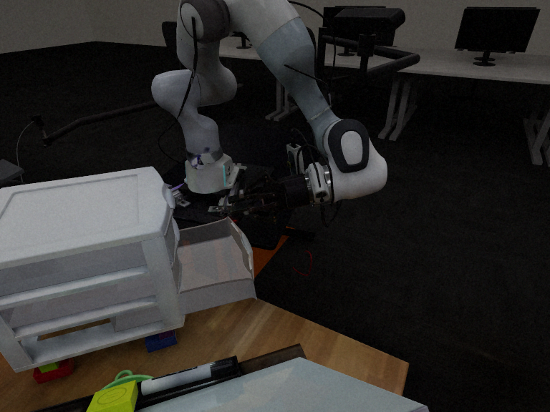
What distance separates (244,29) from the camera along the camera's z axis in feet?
2.22

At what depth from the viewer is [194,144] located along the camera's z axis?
1.06m

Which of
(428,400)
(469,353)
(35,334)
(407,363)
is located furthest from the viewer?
(469,353)

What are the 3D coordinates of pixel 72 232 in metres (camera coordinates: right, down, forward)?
(-0.348, 0.045, 0.576)

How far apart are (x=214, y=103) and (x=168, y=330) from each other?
2.199ft

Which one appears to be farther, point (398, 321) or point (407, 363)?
point (398, 321)

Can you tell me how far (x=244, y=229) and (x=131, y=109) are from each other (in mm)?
746

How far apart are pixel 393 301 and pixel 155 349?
53.48 inches

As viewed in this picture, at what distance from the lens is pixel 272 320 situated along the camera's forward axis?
2.569 feet

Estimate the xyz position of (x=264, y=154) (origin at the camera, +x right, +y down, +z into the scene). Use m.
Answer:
(-0.049, -0.242, 1.579)

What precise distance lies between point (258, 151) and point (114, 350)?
1.09 meters

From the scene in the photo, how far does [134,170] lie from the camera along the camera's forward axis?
2.506 ft

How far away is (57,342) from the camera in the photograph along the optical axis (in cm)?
66.1

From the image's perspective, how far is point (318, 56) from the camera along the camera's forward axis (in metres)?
1.42

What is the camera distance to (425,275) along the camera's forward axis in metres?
1.89

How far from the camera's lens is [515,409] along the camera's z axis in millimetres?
1287

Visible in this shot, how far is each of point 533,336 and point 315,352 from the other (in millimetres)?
1429

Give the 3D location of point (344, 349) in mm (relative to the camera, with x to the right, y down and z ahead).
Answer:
(150, 308, 717)

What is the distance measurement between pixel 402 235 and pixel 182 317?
1.83 meters

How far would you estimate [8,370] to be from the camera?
2.249 feet

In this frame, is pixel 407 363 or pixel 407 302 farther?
pixel 407 302

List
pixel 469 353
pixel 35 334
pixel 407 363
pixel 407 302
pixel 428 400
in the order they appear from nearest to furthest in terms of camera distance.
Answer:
1. pixel 35 334
2. pixel 407 363
3. pixel 428 400
4. pixel 469 353
5. pixel 407 302

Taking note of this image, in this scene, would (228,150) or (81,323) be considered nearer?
(81,323)
